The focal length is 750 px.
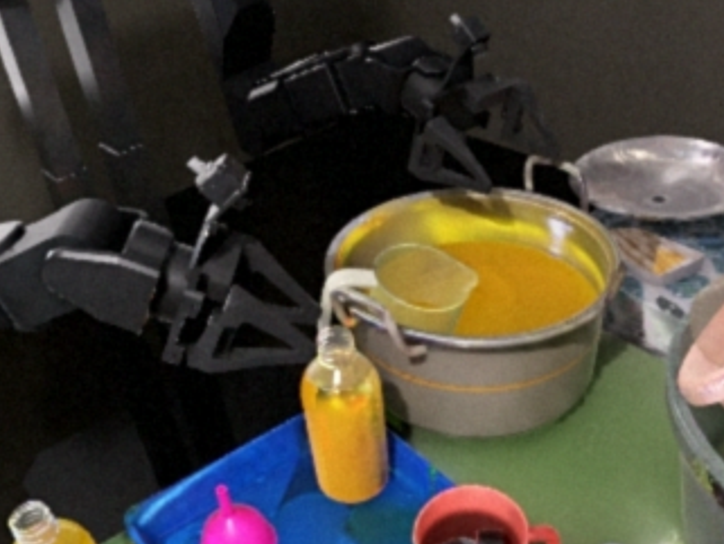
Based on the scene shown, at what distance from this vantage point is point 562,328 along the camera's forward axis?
584 millimetres

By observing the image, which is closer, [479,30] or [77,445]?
[479,30]

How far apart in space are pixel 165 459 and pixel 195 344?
31.23 inches

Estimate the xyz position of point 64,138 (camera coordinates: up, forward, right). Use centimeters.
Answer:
(18.4, 93.0, -38.4)

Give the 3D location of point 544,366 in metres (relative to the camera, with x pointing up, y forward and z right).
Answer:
(-0.075, 0.619, 0.155)

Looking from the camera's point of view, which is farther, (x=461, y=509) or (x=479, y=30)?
(x=479, y=30)

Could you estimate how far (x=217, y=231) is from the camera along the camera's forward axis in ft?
1.83

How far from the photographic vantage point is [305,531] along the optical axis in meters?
0.60

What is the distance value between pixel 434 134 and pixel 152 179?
508 millimetres

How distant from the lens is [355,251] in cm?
75.4

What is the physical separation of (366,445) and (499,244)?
32.2 centimetres

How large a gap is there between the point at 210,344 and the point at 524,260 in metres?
0.40

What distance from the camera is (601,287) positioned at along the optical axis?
0.70m

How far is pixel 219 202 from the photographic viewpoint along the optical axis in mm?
482

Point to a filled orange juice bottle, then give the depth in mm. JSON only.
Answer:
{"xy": [343, 375], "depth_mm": 552}

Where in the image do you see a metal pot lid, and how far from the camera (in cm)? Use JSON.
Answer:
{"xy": [639, 183], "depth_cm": 99.6}

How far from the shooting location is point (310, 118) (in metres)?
0.91

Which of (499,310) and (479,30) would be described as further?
(499,310)

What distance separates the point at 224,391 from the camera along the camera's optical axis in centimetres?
155.5
